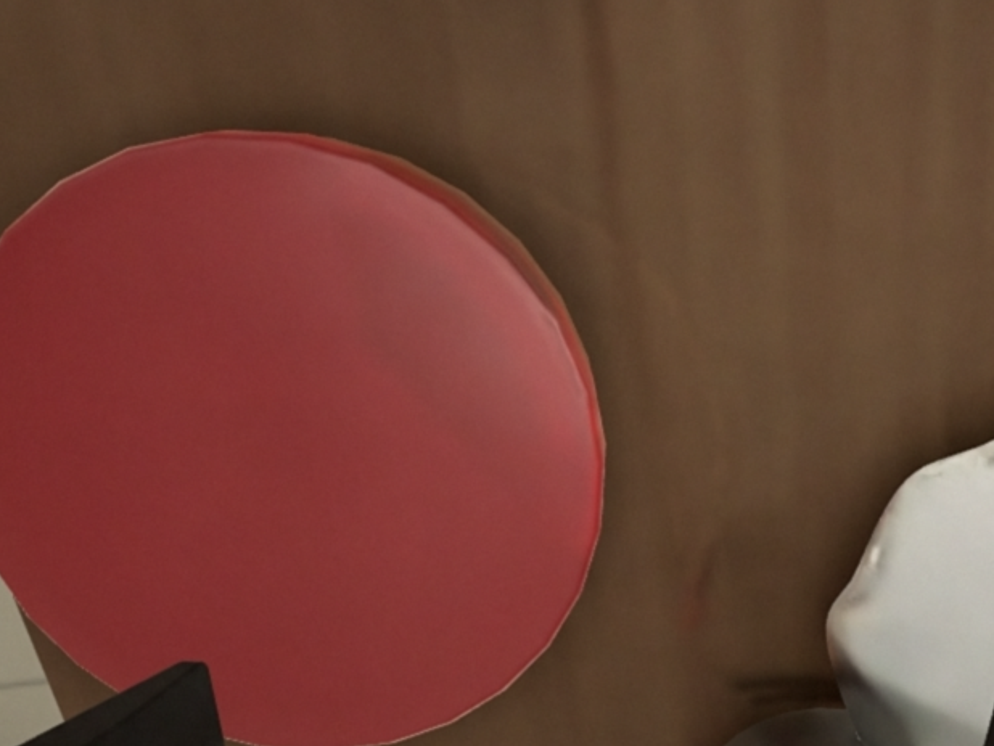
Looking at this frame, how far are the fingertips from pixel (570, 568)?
about 0.054 m
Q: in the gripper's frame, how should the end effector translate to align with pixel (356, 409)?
left 0.040 m, up 0.013 m
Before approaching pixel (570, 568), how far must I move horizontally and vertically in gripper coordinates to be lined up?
left 0.006 m, down 0.015 m
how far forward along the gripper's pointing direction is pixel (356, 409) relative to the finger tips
about 0.056 m
